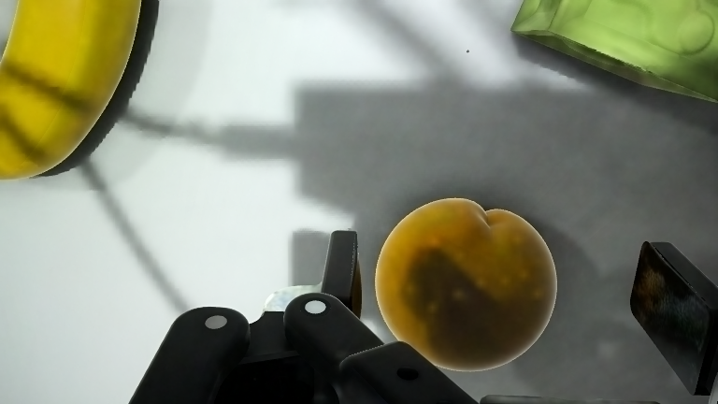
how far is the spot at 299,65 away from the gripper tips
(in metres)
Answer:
0.099
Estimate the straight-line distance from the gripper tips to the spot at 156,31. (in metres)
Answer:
0.142
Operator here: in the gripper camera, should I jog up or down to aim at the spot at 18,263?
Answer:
down
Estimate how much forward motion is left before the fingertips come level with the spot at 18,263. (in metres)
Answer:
0.059
